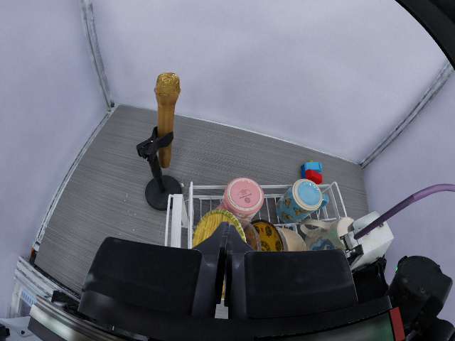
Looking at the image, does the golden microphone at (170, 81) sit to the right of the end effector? no
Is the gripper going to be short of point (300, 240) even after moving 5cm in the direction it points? yes
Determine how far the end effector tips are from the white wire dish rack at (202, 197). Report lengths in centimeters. 37.9cm
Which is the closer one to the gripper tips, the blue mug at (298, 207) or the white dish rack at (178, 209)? the white dish rack
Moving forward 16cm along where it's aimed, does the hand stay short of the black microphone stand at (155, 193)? yes
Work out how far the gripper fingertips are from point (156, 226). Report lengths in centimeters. 42.4cm
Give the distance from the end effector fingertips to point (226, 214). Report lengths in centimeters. 21.8cm
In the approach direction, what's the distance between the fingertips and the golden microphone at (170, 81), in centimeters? 23.7cm
